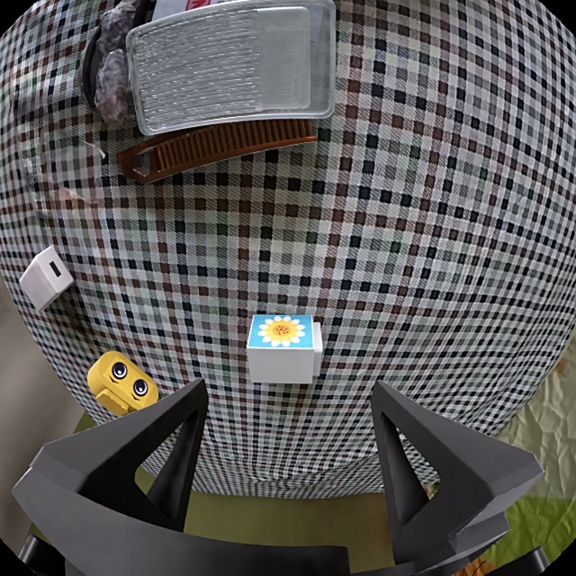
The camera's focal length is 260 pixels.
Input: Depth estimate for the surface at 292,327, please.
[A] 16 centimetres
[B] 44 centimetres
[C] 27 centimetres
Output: [A] 16 centimetres
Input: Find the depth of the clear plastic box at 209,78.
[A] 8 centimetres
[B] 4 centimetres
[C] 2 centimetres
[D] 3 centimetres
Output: [A] 8 centimetres
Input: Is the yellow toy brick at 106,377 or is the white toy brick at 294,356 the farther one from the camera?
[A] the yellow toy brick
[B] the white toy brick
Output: [A] the yellow toy brick
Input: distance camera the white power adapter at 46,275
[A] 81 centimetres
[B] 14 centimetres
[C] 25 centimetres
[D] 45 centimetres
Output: [B] 14 centimetres
